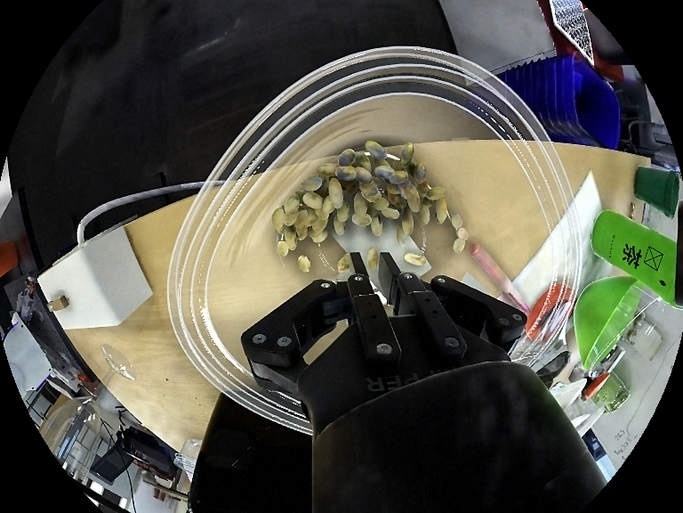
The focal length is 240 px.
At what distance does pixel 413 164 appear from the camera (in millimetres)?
153

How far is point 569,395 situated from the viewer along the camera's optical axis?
9.12 inches

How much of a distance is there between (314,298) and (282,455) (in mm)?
175

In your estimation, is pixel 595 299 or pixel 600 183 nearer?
pixel 600 183

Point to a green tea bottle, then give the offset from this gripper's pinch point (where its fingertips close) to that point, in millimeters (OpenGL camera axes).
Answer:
(610, 238), offset (304, 28, 17)

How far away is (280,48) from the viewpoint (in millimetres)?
649

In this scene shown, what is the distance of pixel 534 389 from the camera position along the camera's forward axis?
0.113 feet

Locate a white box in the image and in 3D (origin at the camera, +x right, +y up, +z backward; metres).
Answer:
(108, 283), at (-0.202, -0.024, -0.138)

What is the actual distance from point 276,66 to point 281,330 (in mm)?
971

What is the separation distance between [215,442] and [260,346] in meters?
0.205

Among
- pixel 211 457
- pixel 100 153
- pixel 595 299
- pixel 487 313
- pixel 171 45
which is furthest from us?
pixel 100 153

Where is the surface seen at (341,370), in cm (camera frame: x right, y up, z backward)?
(0.0, -3.8, -7.5)

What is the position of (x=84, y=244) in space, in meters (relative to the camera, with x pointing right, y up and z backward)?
(-0.243, 0.011, -0.135)

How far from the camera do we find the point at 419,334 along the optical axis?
9.0 cm

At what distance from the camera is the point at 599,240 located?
0.176 m

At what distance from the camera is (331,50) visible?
66.7 centimetres

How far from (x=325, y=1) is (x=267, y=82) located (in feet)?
1.433

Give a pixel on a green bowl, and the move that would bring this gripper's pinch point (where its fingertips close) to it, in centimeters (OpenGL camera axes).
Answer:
[595, 311], offset (30.7, -6.5, -0.5)

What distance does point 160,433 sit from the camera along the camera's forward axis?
34.8cm

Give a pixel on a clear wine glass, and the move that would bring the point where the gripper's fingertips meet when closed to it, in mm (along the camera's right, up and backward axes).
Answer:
(122, 365), offset (-357, -162, -58)

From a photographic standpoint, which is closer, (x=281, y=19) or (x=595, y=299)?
(x=595, y=299)
